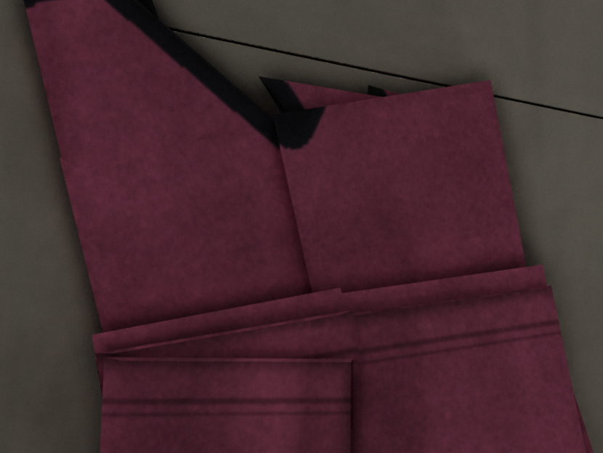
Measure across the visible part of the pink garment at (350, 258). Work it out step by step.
Actual size ≈ 16.9 cm
Edge pixels: (92, 290), (520, 237)
Apparent size = sqrt((520 - 92)^2 + (290 - 237)^2) = 431 px
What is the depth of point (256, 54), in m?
0.263
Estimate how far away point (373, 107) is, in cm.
25.8
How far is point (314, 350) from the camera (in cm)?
23.9
